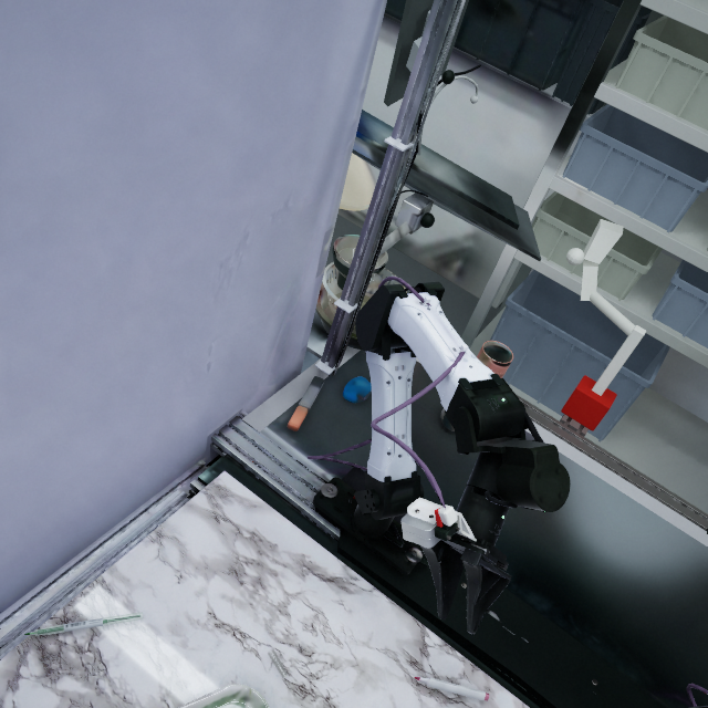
Input: How far away does the orange-grey utensil at (301,414) sit from the point where this was shot?
(a) 354.4 cm (b) 82.9 cm (c) 218.3 cm (d) 134.5 cm
Output: d
Input: Between the blue sponge at (358,386) and the white pen at (450,688), which is at greater depth?
(a) the blue sponge (b) the white pen
Output: a
Input: Is it the case that the dark flat rectangular panel at (461,178) is closer to the camera than point (158,561)?
(a) No (b) Yes
Output: a
Input: Please tell me whether point (99,696) or point (592,673) is farther from the camera.
(a) point (592,673) (b) point (99,696)
Output: a
Input: What is the distance between the camera and point (606,707)?
(a) 27.6 cm (b) 217.6 cm (c) 109.3 cm (d) 54.9 cm
Output: c
